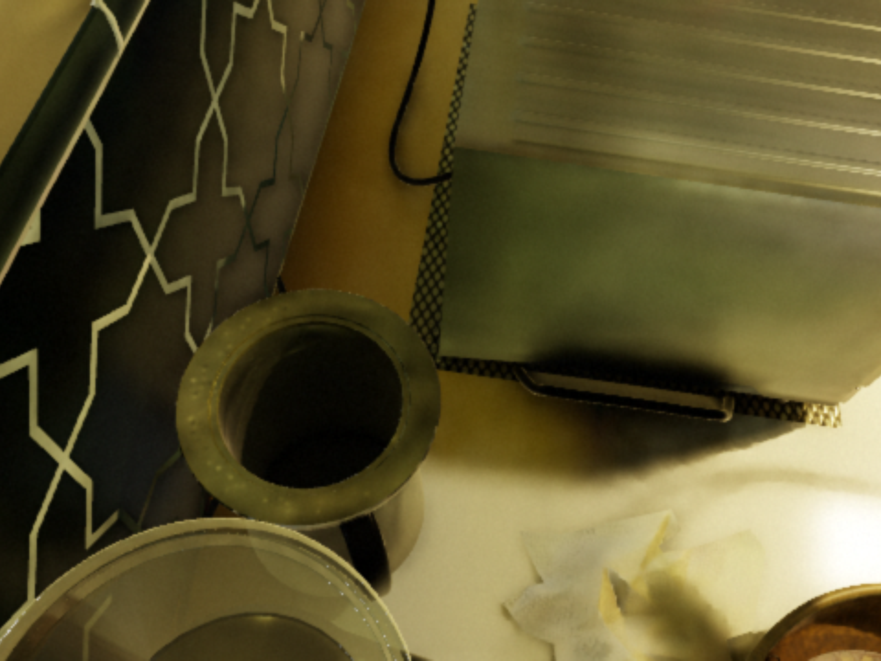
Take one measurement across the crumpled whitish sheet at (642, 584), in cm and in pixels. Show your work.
Physical size ≈ 15.7 cm
Edge pixels: (534, 584), (759, 584)
Apparent size = 759 - 534 = 225 px
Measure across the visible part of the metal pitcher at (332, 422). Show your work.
Physical size ≈ 13.2 cm
Edge pixels: (200, 346), (419, 473)
Apparent size = √((419 - 200)² + (473 - 346)²) = 253 px
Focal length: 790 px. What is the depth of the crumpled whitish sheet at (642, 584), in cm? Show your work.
Distance = focal length × physical size / apparent size = 790 × 15.7 / 225 = 55.1 cm
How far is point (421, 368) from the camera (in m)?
0.41
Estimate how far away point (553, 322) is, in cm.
53.3
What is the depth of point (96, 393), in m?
0.35
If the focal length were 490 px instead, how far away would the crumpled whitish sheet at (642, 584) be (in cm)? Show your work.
Distance = focal length × physical size / apparent size = 490 × 15.7 / 225 = 34.2 cm
